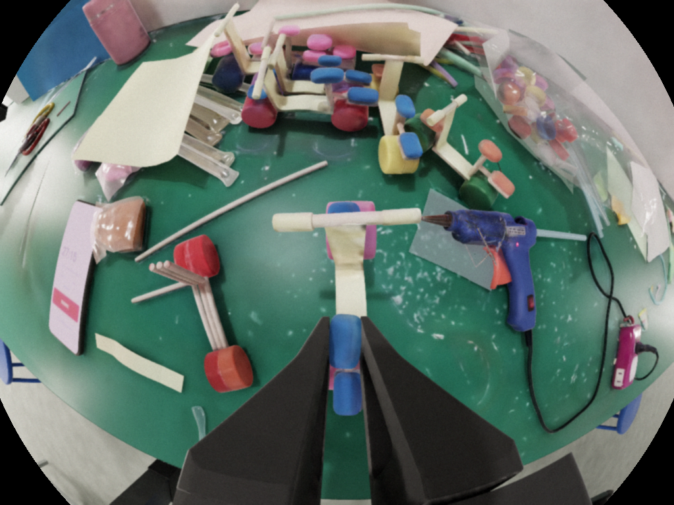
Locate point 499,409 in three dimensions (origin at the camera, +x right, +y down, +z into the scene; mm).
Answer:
(158, 153, 177)

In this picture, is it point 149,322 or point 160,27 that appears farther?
point 160,27

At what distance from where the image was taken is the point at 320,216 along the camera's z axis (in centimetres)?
8.9

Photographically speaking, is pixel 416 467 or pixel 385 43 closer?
pixel 416 467

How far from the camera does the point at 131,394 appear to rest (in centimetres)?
15.8

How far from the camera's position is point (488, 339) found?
7.46 inches

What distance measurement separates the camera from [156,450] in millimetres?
149

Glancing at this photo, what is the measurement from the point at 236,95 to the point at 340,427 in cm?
33.2

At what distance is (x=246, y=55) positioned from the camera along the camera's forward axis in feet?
0.598

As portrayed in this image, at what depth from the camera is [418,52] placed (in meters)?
0.179

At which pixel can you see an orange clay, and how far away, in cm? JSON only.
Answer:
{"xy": [115, 229], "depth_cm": 15.8}

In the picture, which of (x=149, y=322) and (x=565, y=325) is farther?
(x=565, y=325)

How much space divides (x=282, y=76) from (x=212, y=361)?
0.229 metres

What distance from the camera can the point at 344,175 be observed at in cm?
20.8

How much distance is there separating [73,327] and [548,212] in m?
0.542

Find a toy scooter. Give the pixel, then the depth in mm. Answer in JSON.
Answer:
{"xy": [349, 232], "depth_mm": 94}

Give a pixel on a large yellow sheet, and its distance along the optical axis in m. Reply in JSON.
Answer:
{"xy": [172, 89], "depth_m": 0.199}

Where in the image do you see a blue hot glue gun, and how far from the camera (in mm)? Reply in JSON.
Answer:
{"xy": [503, 229], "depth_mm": 181}

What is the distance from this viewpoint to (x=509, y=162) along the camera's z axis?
0.225 m

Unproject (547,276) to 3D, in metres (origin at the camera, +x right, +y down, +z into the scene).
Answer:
(0.225, 0.026, 0.204)

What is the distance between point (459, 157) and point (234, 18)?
1.194 feet
